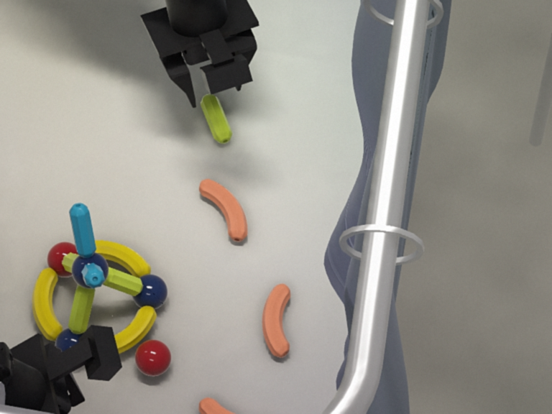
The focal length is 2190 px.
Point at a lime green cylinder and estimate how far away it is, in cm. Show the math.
Pixel: (218, 115)
Edges: (206, 94), (225, 142)
Apparent size = √((225 − 206)² + (142 − 94)²) = 52 px
True size ≈ 5.5 cm
Depth = focal length × true size / apparent size = 2190 × 5.5 / 52 = 231.6 cm
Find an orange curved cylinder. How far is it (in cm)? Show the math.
Pixel: (234, 230)
Edges: (207, 179), (245, 236)
Apparent size = √((245 − 207)² + (236 − 179)²) = 69 px
True size ≈ 7.2 cm
Depth = focal length × true size / apparent size = 2190 × 7.2 / 69 = 228.5 cm
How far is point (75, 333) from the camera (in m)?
2.106
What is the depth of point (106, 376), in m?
1.948
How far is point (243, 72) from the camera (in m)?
2.067
